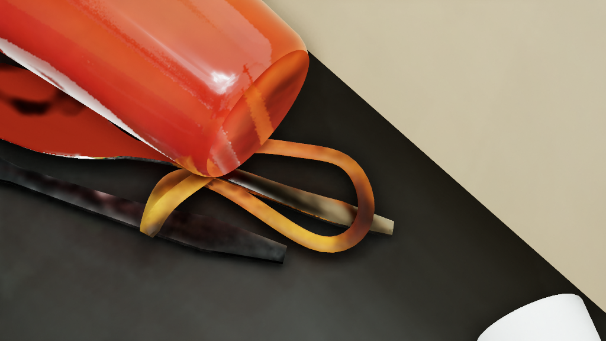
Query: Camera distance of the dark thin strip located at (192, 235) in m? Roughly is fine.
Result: roughly 0.23 metres
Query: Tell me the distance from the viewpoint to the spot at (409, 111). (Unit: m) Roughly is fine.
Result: roughly 0.22 metres
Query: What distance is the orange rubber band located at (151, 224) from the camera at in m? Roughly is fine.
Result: roughly 0.22 metres
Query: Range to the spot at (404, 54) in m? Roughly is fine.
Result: roughly 0.22 metres
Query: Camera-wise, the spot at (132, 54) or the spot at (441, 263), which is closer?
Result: the spot at (132, 54)
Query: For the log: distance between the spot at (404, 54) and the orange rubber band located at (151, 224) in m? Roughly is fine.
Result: roughly 0.08 metres
